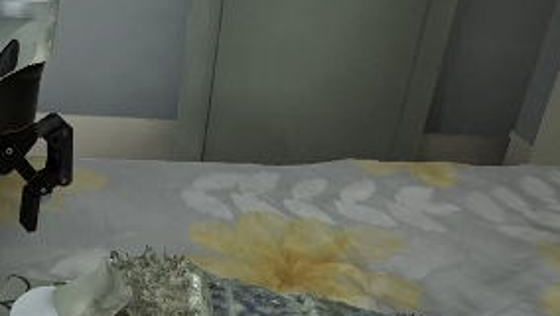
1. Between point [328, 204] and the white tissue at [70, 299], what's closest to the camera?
the white tissue at [70, 299]
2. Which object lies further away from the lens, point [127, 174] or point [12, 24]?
point [127, 174]
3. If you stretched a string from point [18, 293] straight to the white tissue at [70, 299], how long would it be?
approx. 66 mm
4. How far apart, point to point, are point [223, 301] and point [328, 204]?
approx. 651 mm
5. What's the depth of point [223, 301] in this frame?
approx. 881 mm
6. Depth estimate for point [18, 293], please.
approx. 827 mm
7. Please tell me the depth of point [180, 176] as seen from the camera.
approx. 1525 mm
